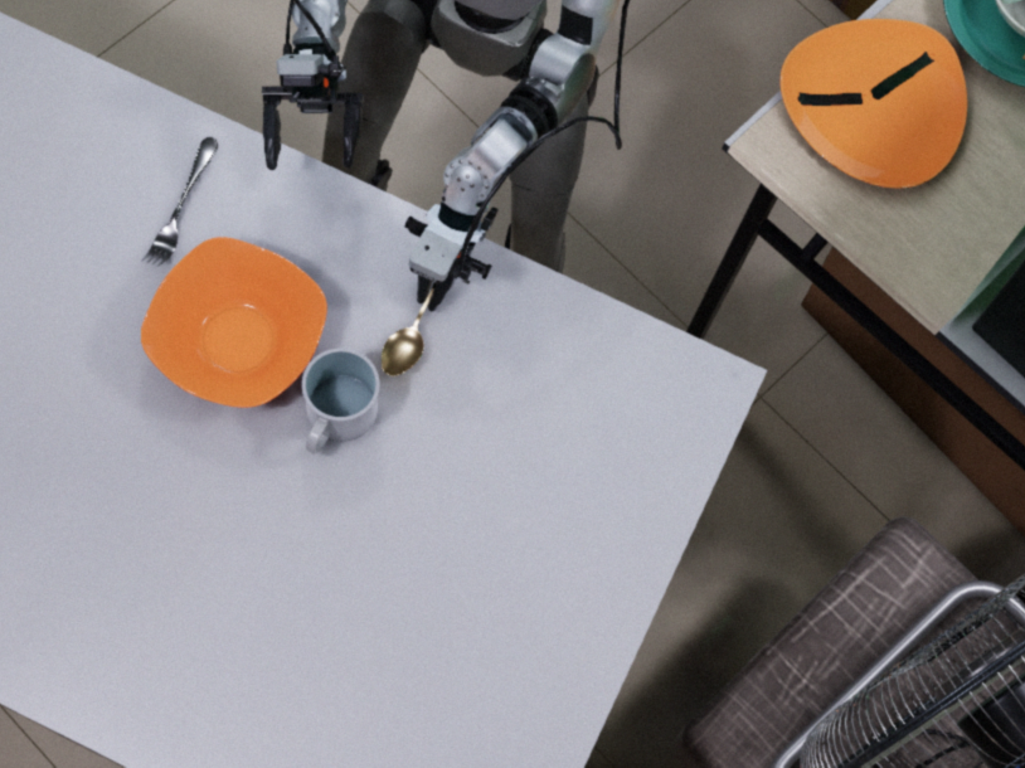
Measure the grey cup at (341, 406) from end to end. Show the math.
Physical size ≈ 11.1 cm
Endpoints: (338, 348), (344, 440)
Size in pixels = √((344 − 338)² + (440 − 348)²) = 92 px
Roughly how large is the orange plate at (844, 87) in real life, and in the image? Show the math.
Physical size ≈ 23.6 cm
Endpoints: (784, 103), (966, 103)
Size in pixels = 966 − 784 = 182 px
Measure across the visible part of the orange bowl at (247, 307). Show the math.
Physical size ≈ 19.3 cm
Endpoints: (198, 396), (270, 251)
Size in pixels = √((270 − 198)² + (396 − 251)²) = 162 px
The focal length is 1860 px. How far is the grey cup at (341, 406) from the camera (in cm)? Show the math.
Depth = focal length × physical size ÷ size in pixels = 1860 × 11.1 ÷ 92 = 224.4 cm
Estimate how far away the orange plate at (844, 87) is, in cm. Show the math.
Depth = focal length × physical size ÷ size in pixels = 1860 × 23.6 ÷ 182 = 241.2 cm
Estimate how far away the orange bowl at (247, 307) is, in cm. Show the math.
Depth = focal length × physical size ÷ size in pixels = 1860 × 19.3 ÷ 162 = 221.6 cm
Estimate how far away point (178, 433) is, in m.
2.134
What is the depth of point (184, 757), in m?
2.007
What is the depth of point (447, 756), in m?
2.031
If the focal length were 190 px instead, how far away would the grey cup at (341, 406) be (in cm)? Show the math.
Depth = focal length × physical size ÷ size in pixels = 190 × 11.1 ÷ 92 = 22.9 cm
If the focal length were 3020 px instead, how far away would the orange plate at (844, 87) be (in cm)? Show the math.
Depth = focal length × physical size ÷ size in pixels = 3020 × 23.6 ÷ 182 = 391.6 cm
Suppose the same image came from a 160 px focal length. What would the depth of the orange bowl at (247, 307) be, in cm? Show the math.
Depth = focal length × physical size ÷ size in pixels = 160 × 19.3 ÷ 162 = 19.1 cm
